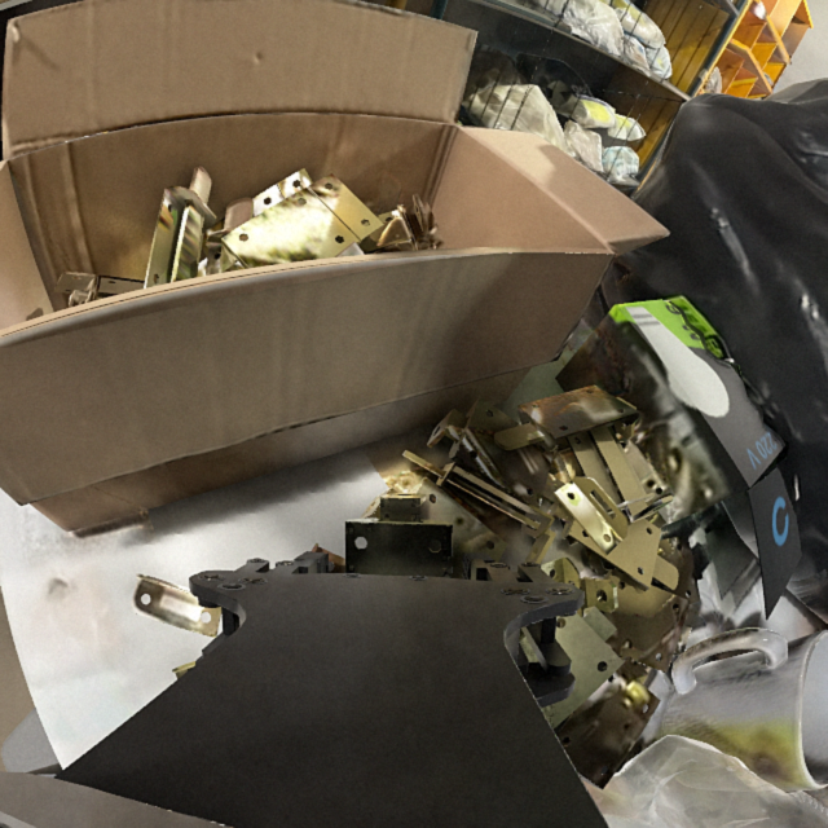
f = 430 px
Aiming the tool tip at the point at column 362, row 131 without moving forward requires 2.0 cm to the left and 21.6 cm up.
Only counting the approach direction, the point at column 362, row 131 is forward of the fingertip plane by 0.9 cm.
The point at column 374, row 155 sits 21.2 cm from the camera.
